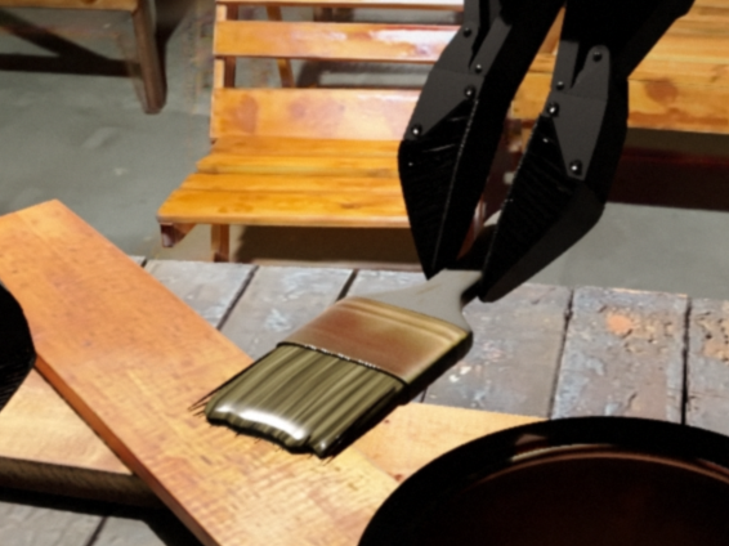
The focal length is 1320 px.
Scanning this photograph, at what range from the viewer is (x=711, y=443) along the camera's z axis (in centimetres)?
46.0

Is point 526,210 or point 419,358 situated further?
point 526,210

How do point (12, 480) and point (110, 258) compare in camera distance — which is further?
point (110, 258)

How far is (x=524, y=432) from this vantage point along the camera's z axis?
18.57 inches

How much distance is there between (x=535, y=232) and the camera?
1.549 ft

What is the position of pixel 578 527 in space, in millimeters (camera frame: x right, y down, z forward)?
(82, 98, 498)

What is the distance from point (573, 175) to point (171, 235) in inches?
67.35

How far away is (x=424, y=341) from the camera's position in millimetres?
432

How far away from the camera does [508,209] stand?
18.62 inches

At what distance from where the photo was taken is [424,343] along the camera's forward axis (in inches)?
16.96

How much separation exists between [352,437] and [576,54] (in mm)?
173

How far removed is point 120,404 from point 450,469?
364 mm

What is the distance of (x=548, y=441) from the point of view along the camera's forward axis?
1.534 feet

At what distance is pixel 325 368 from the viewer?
418 mm

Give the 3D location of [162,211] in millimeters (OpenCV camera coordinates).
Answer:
(-319, -96, 2119)

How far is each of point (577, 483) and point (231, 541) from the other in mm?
236

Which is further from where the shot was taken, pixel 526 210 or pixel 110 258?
pixel 110 258

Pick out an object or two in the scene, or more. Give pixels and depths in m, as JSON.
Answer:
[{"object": "grey handled paint brush", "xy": [317, 407], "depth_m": 0.399}]
